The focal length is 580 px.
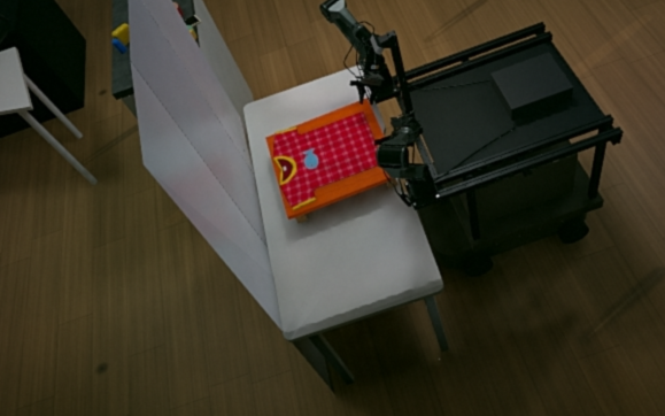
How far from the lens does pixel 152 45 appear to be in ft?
6.028

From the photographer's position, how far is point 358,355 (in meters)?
2.789

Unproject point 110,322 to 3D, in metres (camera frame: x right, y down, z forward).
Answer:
(-1.230, 0.637, 3.299)

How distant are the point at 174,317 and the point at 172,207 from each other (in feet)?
2.504

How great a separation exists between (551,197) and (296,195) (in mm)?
1222

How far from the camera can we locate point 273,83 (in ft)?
13.300

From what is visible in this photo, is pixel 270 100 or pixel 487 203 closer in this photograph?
pixel 487 203

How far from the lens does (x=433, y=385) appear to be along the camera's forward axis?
102.75 inches

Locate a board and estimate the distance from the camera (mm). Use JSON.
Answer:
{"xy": [369, 176], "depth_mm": 2301}

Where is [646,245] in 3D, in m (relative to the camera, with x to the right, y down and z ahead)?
(1.504, 0.178, 2.698)

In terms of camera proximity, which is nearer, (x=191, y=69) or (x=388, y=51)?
(x=191, y=69)

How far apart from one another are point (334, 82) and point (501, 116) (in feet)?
2.727

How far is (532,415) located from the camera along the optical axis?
7.947 feet

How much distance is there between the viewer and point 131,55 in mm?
1618

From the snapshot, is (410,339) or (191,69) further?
(410,339)

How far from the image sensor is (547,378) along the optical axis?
8.163ft

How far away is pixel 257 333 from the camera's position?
9.863 ft

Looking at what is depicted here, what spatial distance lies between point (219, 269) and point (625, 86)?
8.288 feet
